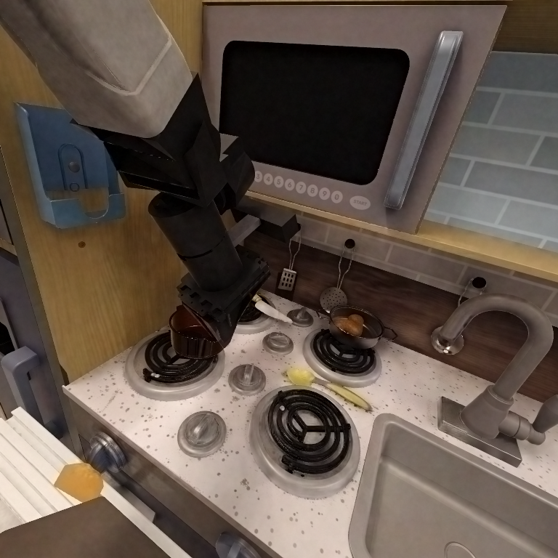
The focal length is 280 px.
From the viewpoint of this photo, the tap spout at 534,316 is 11.8 inches away.
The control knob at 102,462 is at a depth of 13.2 inches.
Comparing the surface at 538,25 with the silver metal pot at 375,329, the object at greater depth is the silver metal pot at 375,329.
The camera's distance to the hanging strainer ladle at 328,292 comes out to 21.7 inches.
